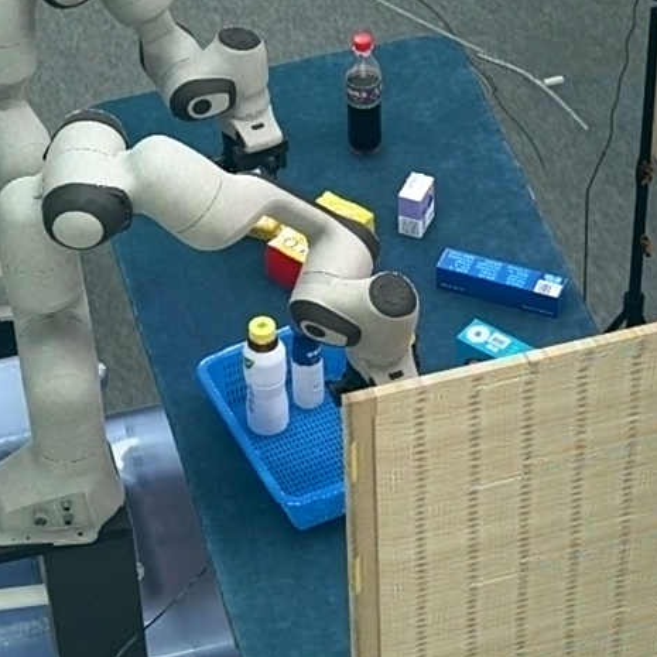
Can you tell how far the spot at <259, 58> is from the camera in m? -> 4.24
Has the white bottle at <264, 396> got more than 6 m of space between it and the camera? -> no
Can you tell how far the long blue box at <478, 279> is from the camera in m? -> 4.32
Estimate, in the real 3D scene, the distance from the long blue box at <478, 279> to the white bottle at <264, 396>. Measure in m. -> 0.46
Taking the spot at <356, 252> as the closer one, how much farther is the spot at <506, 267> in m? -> 0.61
